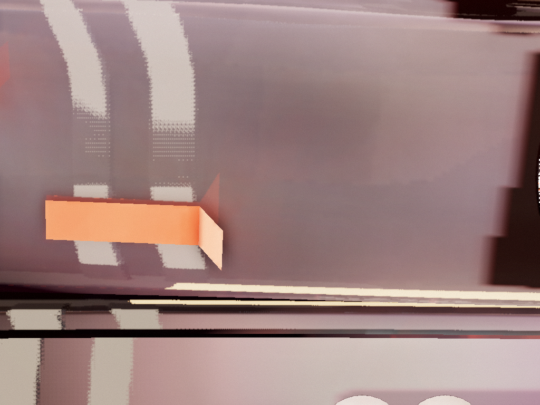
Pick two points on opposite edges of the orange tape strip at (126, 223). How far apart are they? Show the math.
Actual size ≈ 6.8 cm
Opposite edges: (45, 209), (222, 240)
Apparent size = √((222 − 45)² + (240 − 209)²) = 180 px
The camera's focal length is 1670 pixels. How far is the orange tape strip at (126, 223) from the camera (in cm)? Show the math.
Distance from the camera = focal length × actual size / apparent size = 1670 × 6.8 / 180 = 63.1 cm
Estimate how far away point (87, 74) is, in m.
0.60
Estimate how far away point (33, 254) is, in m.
0.63
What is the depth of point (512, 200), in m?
0.62
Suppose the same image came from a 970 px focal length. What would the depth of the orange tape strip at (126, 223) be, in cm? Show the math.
Distance from the camera = focal length × actual size / apparent size = 970 × 6.8 / 180 = 36.6 cm
